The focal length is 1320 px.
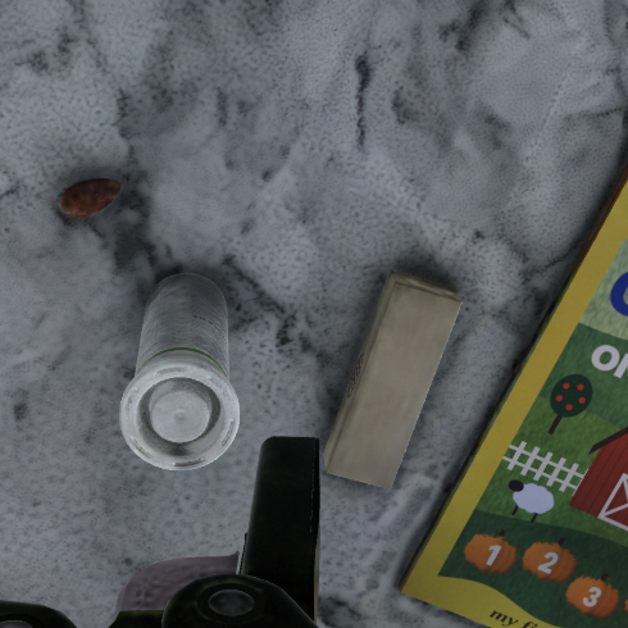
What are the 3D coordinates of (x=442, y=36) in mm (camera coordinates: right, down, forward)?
(43, -92, 431)

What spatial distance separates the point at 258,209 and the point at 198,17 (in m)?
0.068

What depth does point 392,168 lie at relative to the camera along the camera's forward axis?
0.446 metres

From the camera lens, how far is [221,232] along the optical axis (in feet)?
1.477

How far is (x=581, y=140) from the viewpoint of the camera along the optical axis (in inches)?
17.60

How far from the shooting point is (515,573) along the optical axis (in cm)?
49.8

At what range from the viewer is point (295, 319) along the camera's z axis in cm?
46.4

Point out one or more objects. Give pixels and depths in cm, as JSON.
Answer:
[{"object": "wooden block", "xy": [410, 301], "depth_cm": 44.8}, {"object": "almond", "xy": [101, 191], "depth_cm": 43.5}]

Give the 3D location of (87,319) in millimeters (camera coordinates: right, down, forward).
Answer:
(-78, 2, 458)

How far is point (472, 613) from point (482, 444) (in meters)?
0.071

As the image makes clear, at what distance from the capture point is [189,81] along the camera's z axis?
1.413 ft

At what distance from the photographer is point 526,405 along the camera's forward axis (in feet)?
1.554

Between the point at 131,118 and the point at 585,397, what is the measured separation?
0.616 ft

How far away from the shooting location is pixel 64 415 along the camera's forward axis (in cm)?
47.1
